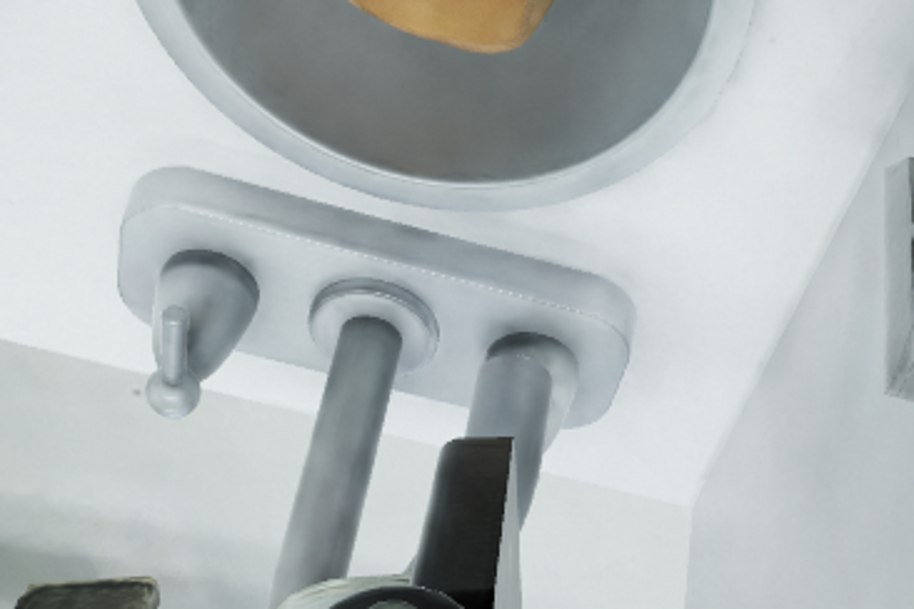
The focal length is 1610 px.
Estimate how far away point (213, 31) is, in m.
0.440
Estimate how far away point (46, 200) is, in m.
0.489
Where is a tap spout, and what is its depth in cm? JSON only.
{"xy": [365, 375], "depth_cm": 47.1}
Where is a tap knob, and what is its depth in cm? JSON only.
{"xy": [206, 280], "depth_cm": 47.1}
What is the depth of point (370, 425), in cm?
46.3
